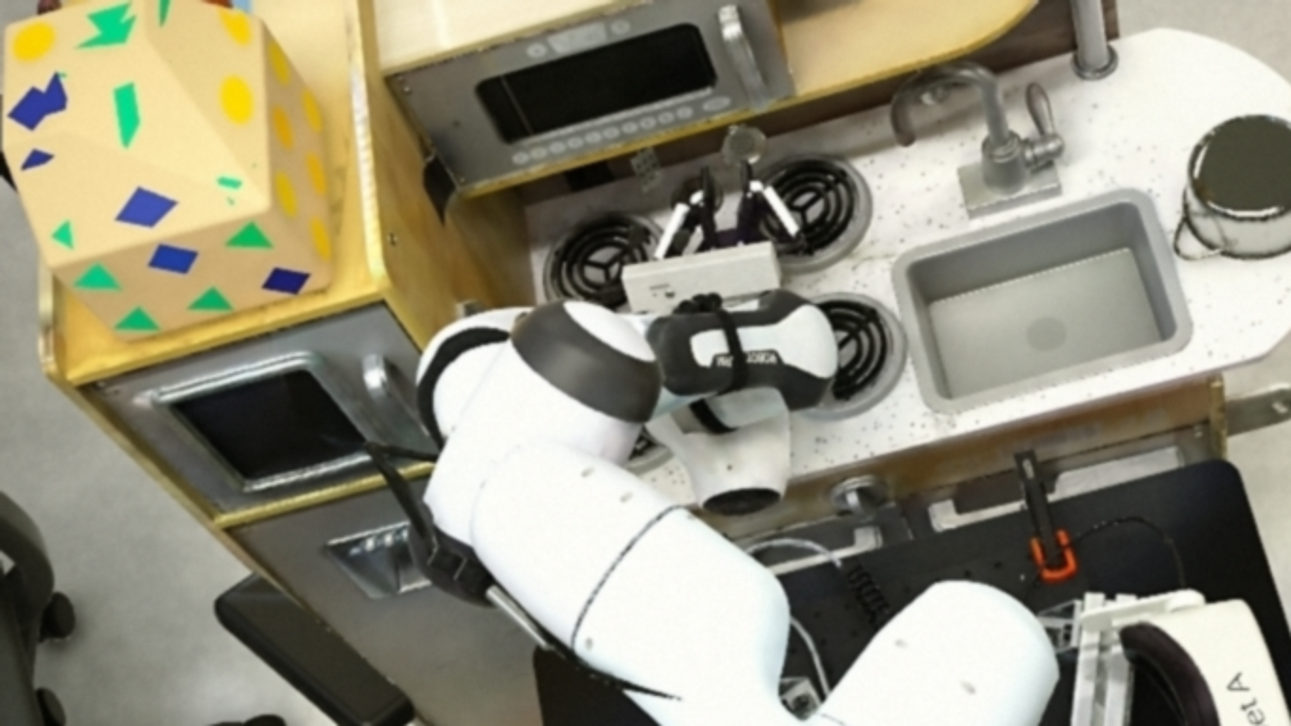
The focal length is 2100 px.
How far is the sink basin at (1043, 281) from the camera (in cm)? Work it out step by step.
Physical size ≈ 25.5 cm
Edges: (906, 340), (1173, 264)
Size in pixels = √((1173 − 906)² + (340 − 264)²) = 278 px
Distance = focal length × physical size / size in pixels = 2100 × 25.5 / 278 = 192.6 cm
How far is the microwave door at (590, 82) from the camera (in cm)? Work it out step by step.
Physical size ≈ 30.9 cm
Edges: (422, 125), (778, 36)
Size in pixels = √((778 − 422)² + (125 − 36)²) = 367 px
Distance = focal length × physical size / size in pixels = 2100 × 30.9 / 367 = 176.8 cm
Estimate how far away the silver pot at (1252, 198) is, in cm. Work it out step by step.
Physical size ≈ 13.2 cm
Edges: (1244, 259), (1271, 115)
Size in pixels = √((1271 − 1244)² + (259 − 115)²) = 147 px
Distance = focal length × physical size / size in pixels = 2100 × 13.2 / 147 = 188.6 cm
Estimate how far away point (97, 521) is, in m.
2.82
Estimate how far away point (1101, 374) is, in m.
1.91
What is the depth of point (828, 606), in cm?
171.0
